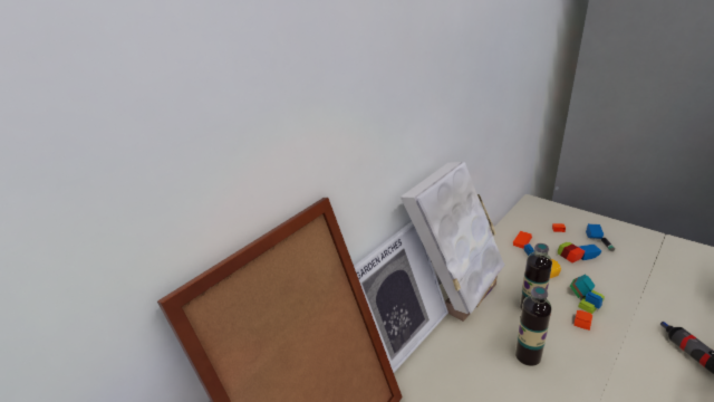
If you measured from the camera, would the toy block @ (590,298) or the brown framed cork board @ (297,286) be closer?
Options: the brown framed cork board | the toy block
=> the brown framed cork board
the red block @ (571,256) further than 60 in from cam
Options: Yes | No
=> No
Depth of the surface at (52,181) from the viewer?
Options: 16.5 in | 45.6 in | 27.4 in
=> 16.5 in
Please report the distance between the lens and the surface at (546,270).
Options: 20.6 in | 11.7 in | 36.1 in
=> 36.1 in
